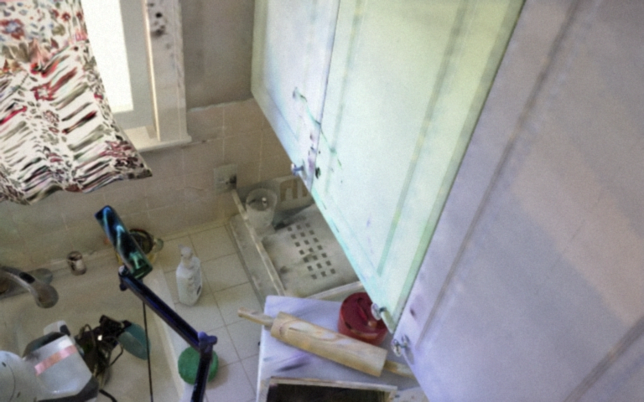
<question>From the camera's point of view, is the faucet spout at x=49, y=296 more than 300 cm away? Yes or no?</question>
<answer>No</answer>
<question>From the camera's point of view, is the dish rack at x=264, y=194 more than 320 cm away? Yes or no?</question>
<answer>No</answer>
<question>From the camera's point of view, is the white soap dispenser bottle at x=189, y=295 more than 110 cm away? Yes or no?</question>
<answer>Yes</answer>
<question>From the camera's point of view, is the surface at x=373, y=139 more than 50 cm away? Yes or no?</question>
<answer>Yes</answer>
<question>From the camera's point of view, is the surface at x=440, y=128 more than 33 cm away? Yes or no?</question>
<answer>Yes</answer>
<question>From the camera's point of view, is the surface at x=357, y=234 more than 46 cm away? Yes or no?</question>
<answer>Yes</answer>
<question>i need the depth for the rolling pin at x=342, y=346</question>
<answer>Roughly 135.0 cm</answer>
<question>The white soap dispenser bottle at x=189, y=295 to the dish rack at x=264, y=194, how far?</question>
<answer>Roughly 38.6 cm</answer>
